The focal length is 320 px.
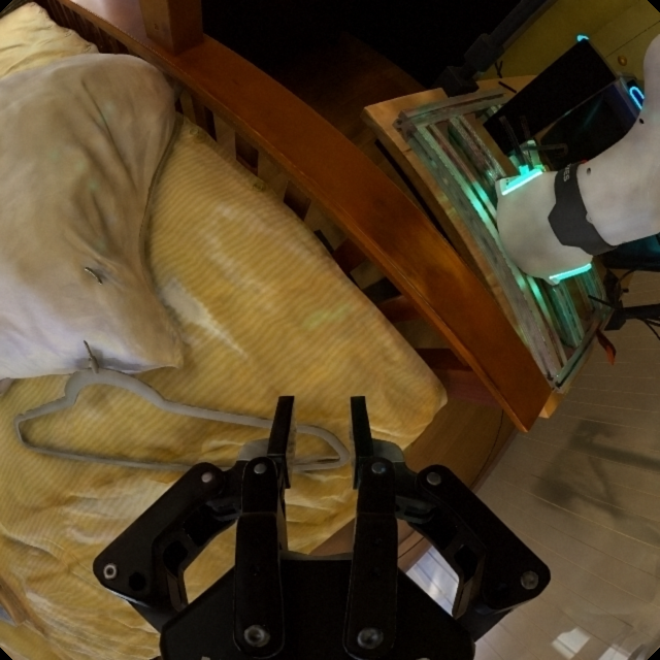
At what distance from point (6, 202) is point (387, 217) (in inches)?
12.70

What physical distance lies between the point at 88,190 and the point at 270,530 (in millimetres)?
264

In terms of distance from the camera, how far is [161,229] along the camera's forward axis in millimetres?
318

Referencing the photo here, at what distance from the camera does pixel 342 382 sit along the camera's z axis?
13.26 inches

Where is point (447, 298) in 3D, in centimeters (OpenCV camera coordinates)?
(10.5, -2.8, 26.9)

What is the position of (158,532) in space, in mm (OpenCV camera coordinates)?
(-52, 61, 71)

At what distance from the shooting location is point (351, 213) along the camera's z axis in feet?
0.828

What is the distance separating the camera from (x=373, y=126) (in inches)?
16.20

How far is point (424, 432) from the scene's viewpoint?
1253 mm

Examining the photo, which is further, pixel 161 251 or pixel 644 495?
pixel 644 495

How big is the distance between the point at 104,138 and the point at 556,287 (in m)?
0.616

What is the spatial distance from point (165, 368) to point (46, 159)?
24.3cm

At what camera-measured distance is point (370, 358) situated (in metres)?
0.351

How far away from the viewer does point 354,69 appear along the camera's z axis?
1281 mm

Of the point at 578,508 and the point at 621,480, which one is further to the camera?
the point at 578,508

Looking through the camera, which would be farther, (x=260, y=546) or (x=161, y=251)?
(x=161, y=251)

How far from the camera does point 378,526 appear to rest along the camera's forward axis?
0.075 meters
